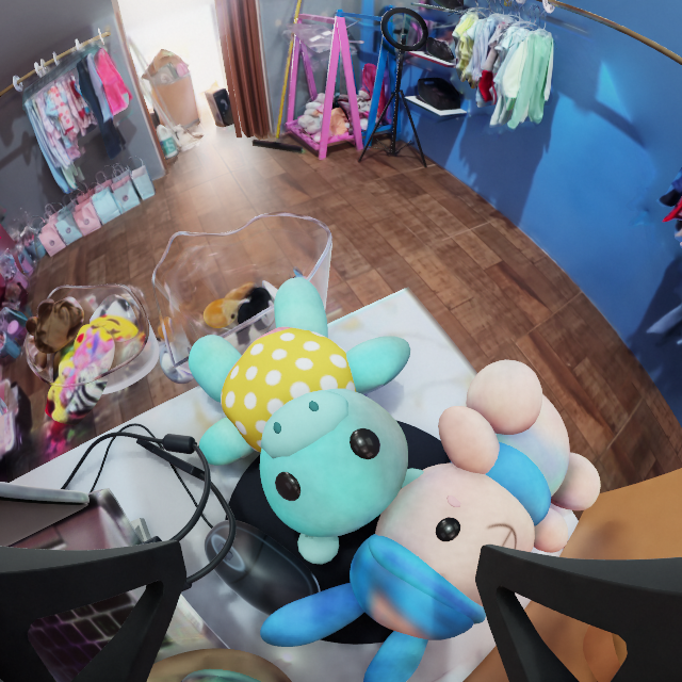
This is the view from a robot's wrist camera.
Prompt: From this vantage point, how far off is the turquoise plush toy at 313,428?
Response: 0.155 m

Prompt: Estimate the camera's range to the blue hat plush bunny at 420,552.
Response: 0.140 m

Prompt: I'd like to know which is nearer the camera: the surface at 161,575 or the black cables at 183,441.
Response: the surface at 161,575

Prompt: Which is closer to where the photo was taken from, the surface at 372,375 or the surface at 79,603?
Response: the surface at 79,603

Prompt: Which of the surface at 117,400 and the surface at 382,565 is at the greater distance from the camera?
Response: the surface at 117,400

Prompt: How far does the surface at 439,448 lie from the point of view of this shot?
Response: 0.254 m

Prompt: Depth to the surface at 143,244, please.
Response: 1.498 m

